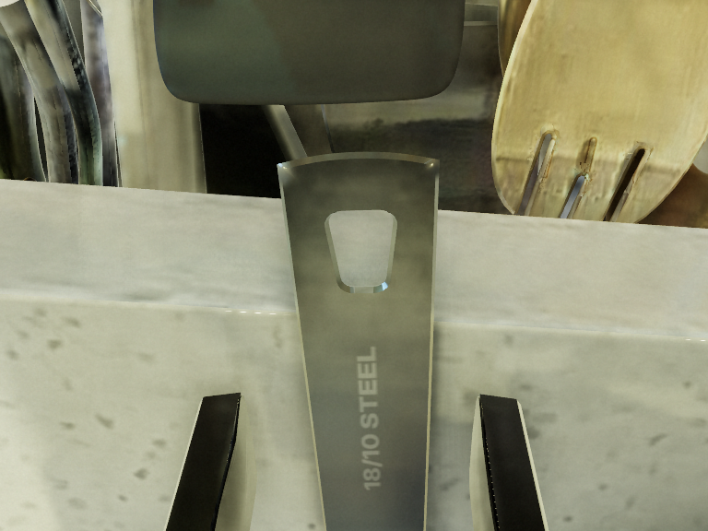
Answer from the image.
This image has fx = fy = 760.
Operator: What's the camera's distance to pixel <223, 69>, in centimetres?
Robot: Approximately 19.5 cm.
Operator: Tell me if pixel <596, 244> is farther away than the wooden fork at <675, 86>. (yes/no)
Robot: no
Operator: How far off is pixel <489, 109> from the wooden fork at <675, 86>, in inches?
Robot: I'd say 2.8 in.
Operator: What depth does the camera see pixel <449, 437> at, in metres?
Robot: Looks like 0.142 m.
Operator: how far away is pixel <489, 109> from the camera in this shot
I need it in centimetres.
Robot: Depth: 25.8 cm.
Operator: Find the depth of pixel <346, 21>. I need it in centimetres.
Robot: It's roughly 19.3 cm from the lens.
